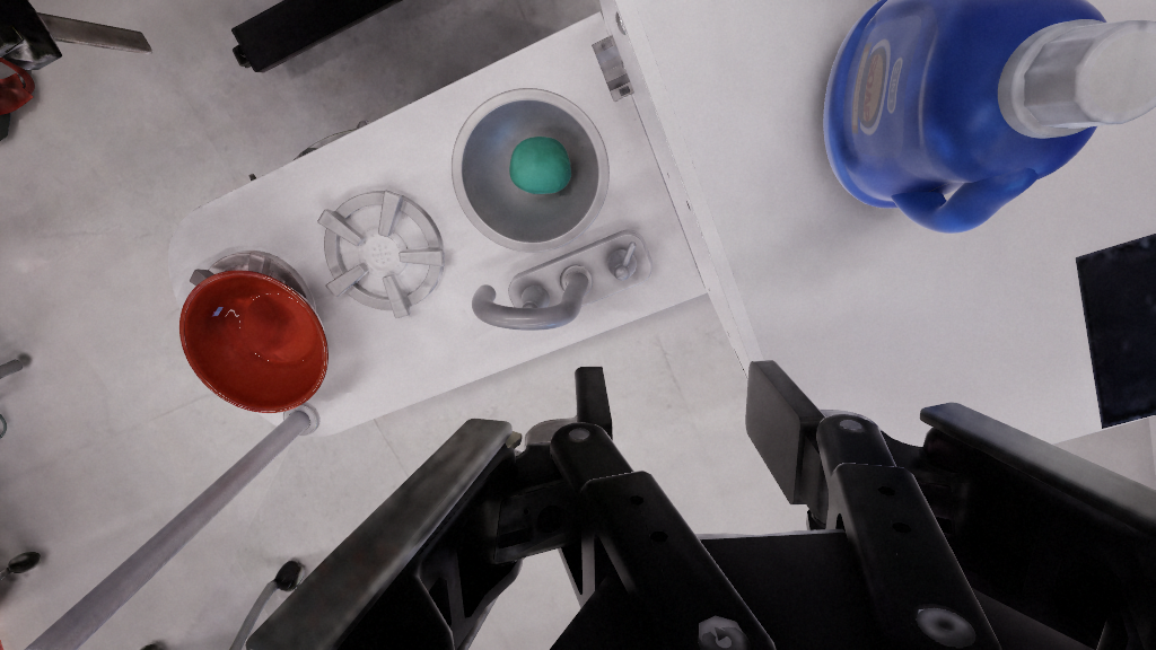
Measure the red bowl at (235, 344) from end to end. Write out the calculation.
Real span ≈ 15.9 cm
Edges: (197, 284), (310, 397)
Span in pixels = sqrt((310 - 197)^2 + (397 - 284)^2) = 160 px
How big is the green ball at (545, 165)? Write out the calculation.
Real span ≈ 6.5 cm
Edges: (509, 165), (570, 165)
Span in pixels = 570 - 509 = 61 px
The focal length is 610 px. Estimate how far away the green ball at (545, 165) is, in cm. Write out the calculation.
Distance = focal length * real span / span in pixels = 610 * 6.5 / 61 = 65.0 cm
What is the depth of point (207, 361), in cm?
66.5
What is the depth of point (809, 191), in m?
0.258
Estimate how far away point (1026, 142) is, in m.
0.151
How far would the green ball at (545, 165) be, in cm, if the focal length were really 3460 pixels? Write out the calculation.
Distance = focal length * real span / span in pixels = 3460 * 6.5 / 61 = 368.7 cm
